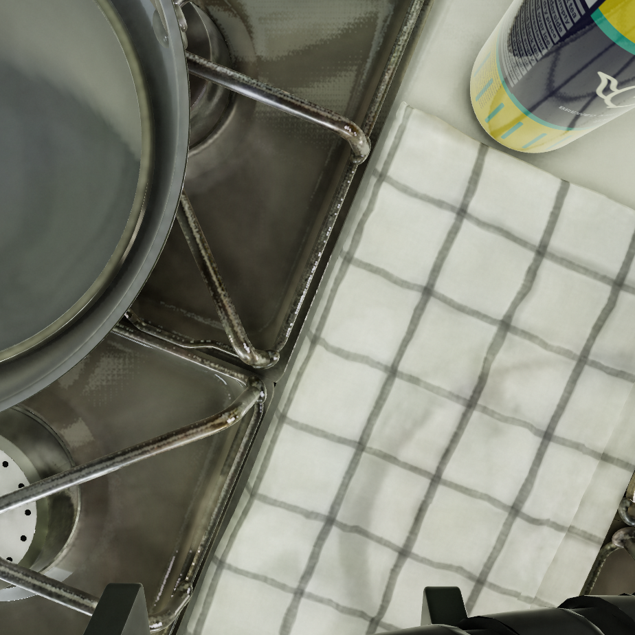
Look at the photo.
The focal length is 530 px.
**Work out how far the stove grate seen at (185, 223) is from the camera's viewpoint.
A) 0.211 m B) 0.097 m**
A

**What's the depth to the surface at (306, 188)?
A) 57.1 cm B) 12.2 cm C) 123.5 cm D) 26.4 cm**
D

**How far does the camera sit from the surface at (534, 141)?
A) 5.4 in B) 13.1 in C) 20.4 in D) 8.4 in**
D

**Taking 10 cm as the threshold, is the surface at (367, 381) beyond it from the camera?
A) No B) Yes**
B

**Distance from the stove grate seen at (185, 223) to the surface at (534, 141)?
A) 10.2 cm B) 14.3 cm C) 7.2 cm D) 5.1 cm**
B

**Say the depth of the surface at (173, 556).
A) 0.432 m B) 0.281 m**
B

